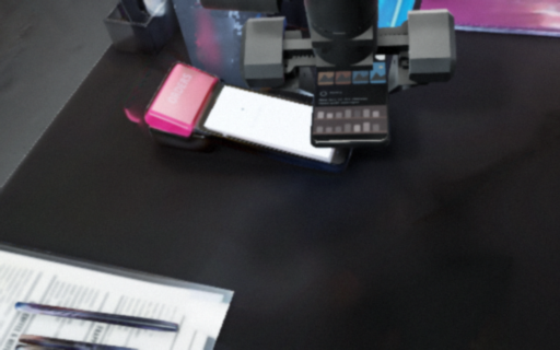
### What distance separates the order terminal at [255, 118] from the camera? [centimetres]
approximately 67.7 centimetres

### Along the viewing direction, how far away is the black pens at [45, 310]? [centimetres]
approximately 58.1 centimetres

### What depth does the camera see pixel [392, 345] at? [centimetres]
approximately 52.5 centimetres

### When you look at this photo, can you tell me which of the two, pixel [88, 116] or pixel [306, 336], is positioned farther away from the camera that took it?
pixel [88, 116]

